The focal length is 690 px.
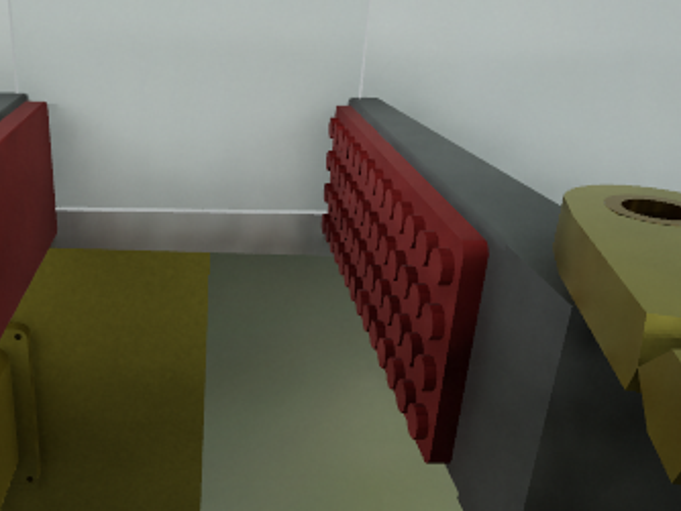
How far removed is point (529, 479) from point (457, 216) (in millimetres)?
22

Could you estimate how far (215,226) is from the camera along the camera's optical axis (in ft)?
0.365

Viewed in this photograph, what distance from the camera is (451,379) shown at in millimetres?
60

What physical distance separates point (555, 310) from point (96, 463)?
695 millimetres

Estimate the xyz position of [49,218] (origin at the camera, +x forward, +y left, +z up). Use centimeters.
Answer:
(9.9, 4.4, 0.6)

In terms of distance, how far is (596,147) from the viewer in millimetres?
118

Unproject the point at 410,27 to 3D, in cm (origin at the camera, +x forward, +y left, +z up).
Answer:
(10.5, -1.0, 3.4)

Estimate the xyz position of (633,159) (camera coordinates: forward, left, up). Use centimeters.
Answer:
(12.0, -4.6, 1.5)

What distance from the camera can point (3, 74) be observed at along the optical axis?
3.76 inches

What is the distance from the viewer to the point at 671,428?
0.029 meters

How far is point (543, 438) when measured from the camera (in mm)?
48

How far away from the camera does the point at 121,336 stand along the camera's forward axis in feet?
1.997

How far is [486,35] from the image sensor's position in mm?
107

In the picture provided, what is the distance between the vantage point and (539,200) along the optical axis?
2.51 inches
